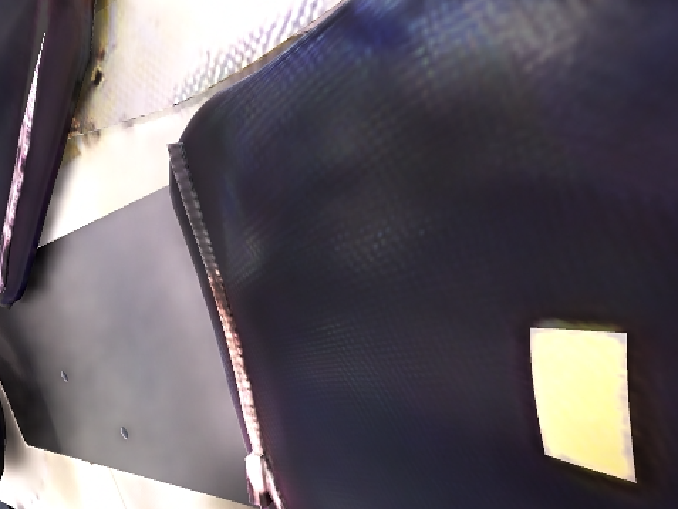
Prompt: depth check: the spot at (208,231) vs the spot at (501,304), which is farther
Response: the spot at (208,231)

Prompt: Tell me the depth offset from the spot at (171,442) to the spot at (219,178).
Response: -10.2 cm

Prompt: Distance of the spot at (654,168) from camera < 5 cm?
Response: no

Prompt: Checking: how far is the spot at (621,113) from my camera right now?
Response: 8.9 cm

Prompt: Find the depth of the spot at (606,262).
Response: 9.6 cm

